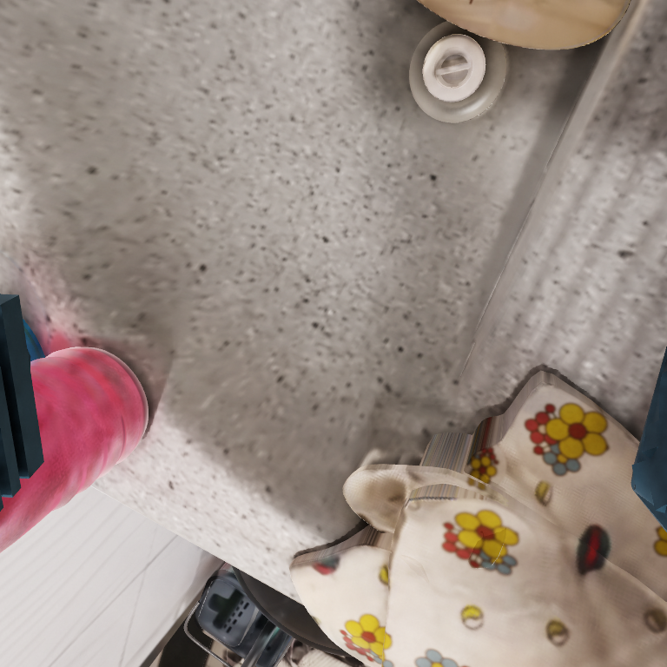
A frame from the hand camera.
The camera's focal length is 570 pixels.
Checking: how far is the white sink plug at pixel <460, 61> from my camera right now? Reply in plain English. -> The z-distance from the camera to the white sink plug at pixel <460, 61> is 33.2 centimetres.
how far is it the white sink plug at pixel <460, 61> to the spot at <363, 324>
Reply in plain English. -> From the white sink plug at pixel <460, 61> to the spot at <363, 324> it is 16.4 centimetres.
Is it the spot at <363, 324> or the spot at <547, 460> that's closer to the camera? Reply in plain English. -> Depth-wise, of the spot at <363, 324> and the spot at <547, 460>, the nearer is the spot at <547, 460>.
How far from the camera would you say the spot at <128, 601> is? Reply in plain English. -> The spot at <128, 601> has a depth from the camera of 87.4 centimetres.
Where along the depth axis is the spot at <174, 416>, counting from the camera? Reply in plain English. -> Measured from the camera, the spot at <174, 416> is 27.7 centimetres away.
What distance separates the spot at <14, 287> from the camera? Reply in plain English. -> From the viewpoint of this photo, the spot at <14, 287> is 27.7 centimetres away.
Depth estimate for the spot at <104, 111>, please. Reply in plain English. -> Looking through the camera, the spot at <104, 111> is about 29.8 centimetres away.
